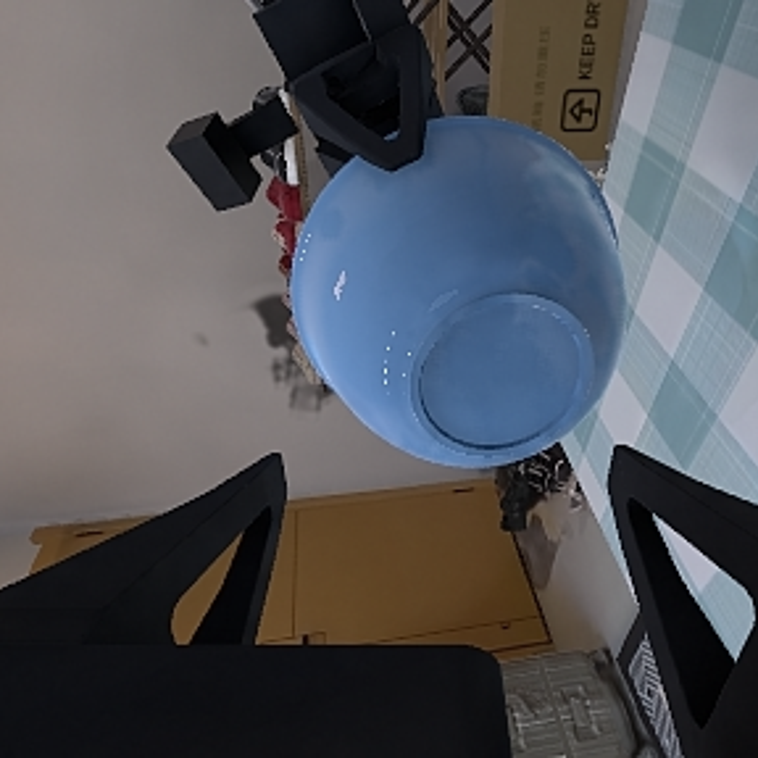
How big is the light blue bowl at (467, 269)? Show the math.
True size ≈ 14.4 cm
Edge pixels: (315, 368), (614, 223)
Size in pixels = √((614 − 315)² + (368 − 223)²) = 332 px
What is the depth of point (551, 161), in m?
0.230
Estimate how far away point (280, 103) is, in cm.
29.1
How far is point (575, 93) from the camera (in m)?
1.346
